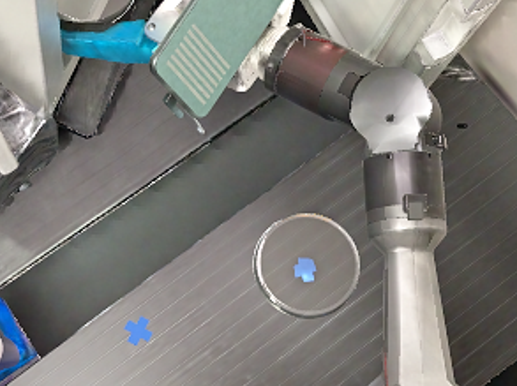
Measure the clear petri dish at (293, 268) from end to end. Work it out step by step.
Real size ≈ 9.5 cm
Edge pixels: (252, 266), (359, 266)
Apparent size = 359 − 252 = 107 px
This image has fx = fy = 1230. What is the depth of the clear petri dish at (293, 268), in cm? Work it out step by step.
Depth = focal length × real size ÷ apparent size = 1230 × 9.5 ÷ 107 = 109.2 cm
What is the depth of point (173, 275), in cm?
110.5
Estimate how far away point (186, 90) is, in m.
0.905
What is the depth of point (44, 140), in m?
1.062
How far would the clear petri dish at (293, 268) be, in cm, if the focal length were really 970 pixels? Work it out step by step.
Depth = focal length × real size ÷ apparent size = 970 × 9.5 ÷ 107 = 86.1 cm
